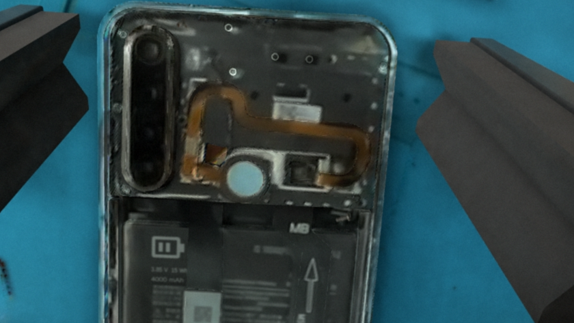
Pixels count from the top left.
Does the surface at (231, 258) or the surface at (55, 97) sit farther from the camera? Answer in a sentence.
The surface at (231, 258) is the more distant one.
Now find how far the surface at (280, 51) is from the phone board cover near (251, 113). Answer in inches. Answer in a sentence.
That's roughly 0.7 inches.
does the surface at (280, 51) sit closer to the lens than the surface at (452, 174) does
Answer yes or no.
No.
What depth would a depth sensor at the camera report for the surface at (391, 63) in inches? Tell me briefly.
About 4.7 inches from the camera.
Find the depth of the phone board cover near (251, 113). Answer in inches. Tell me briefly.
4.7 inches, roughly.
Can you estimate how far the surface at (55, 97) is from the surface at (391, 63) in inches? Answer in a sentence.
That's roughly 3.0 inches.
